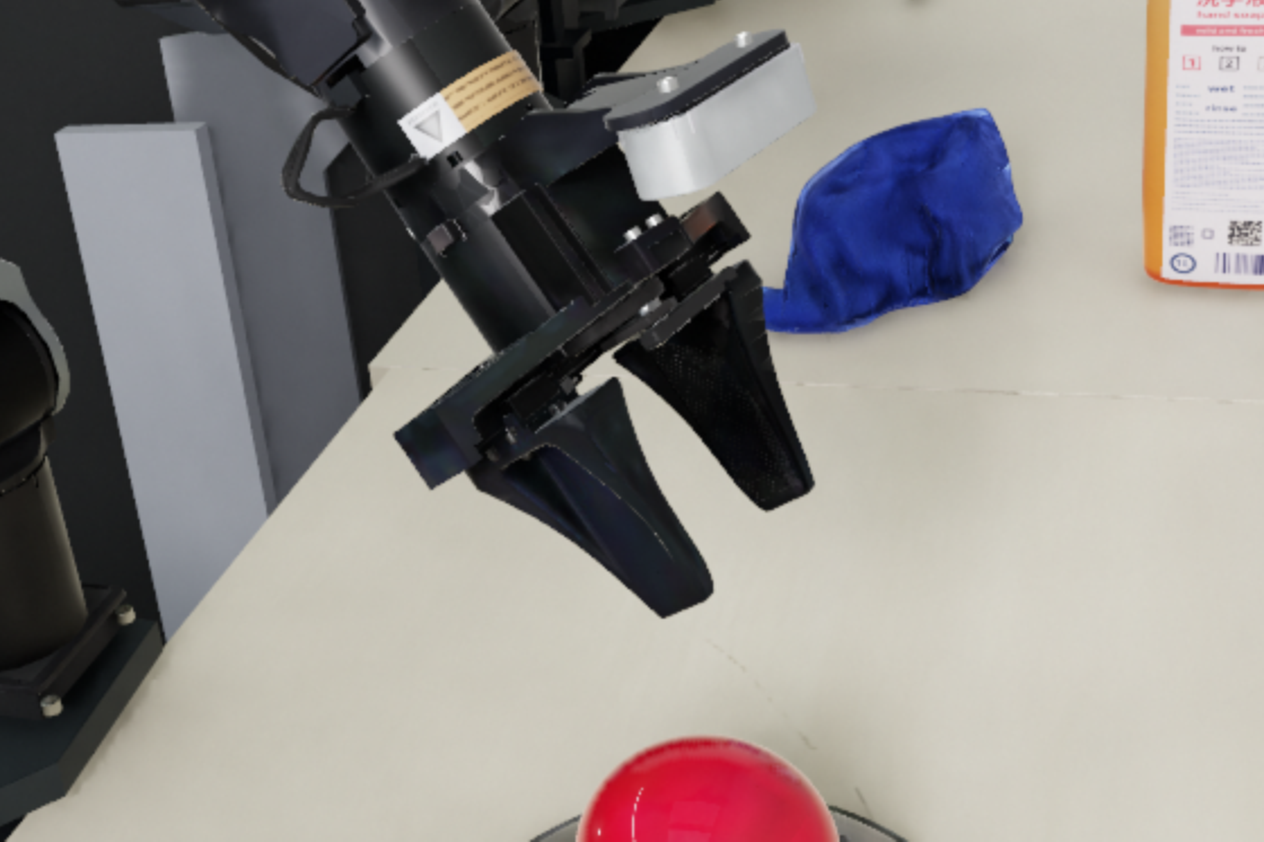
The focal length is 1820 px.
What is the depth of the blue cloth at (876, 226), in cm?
115.9
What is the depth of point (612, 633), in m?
0.851
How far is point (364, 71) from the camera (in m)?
0.532
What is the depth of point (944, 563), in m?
0.871
